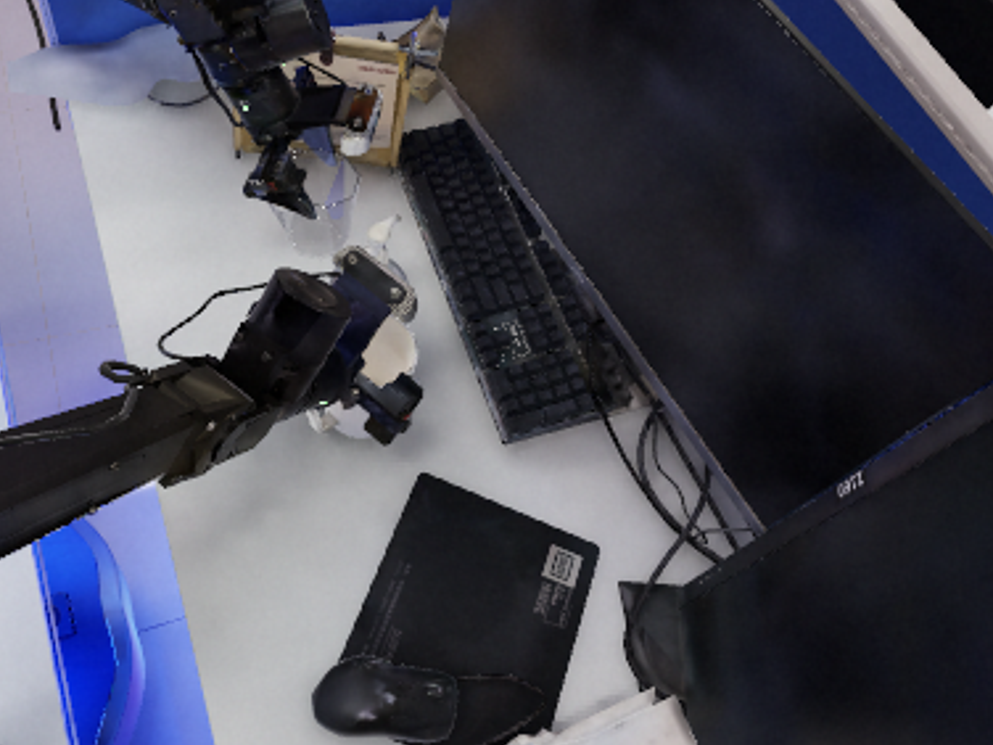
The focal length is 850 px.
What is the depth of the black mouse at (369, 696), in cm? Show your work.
Real size ≈ 12.5 cm
Edge pixels: (311, 692), (456, 703)
Size in the image = √((456 − 311)² + (703 − 692)²) = 145 px
Distance = focal length × real size / size in the image = 850 × 12.5 / 145 = 73.3 cm
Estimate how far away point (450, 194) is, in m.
1.032
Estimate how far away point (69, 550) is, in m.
1.278
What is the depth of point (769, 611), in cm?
68.6
